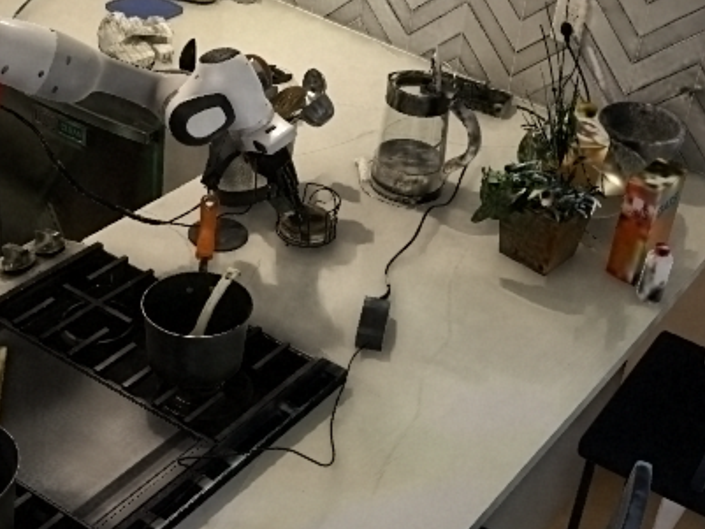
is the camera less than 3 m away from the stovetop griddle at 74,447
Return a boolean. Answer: True
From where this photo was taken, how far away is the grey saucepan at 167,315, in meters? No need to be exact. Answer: Maybe 2.1 m.
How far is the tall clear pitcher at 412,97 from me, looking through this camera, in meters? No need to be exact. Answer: 2.4 m, roughly.
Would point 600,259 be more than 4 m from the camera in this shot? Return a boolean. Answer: False
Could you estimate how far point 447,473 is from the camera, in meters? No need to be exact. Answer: Depth: 1.9 m.
